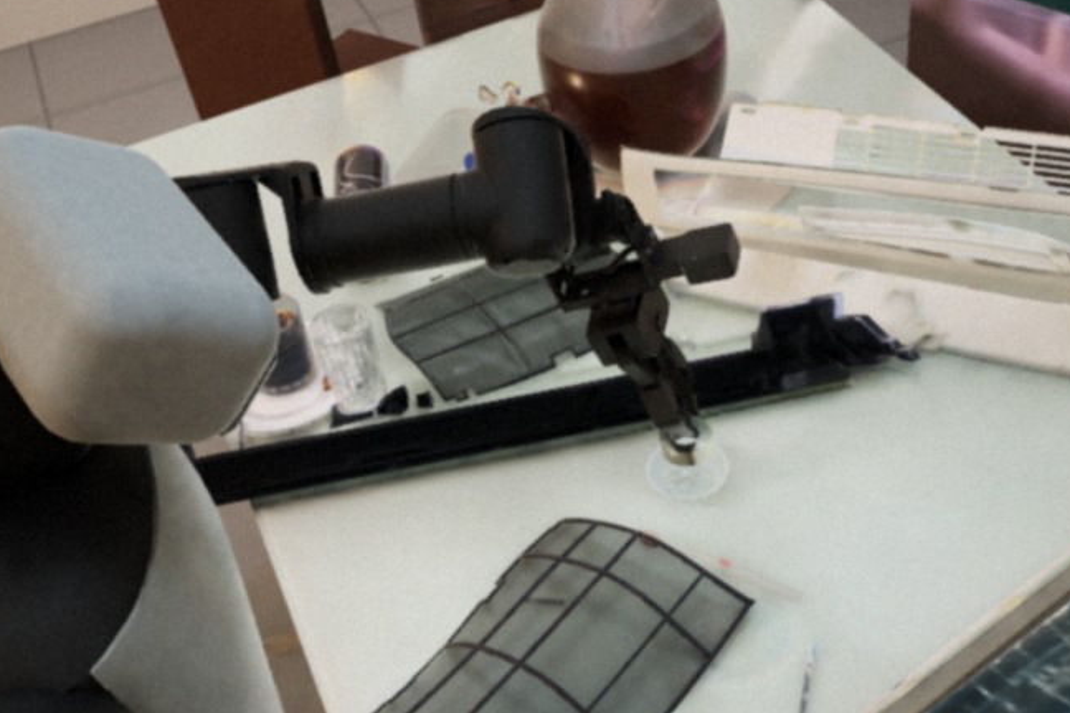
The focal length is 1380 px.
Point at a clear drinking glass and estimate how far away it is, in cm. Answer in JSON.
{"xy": [357, 368], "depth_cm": 146.1}
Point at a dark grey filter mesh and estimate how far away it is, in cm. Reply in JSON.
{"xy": [567, 689], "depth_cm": 119.8}
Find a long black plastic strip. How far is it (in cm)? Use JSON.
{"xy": [223, 474], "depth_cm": 145.2}
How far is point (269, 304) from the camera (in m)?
0.632
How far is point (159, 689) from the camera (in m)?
0.639
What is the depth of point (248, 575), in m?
2.409
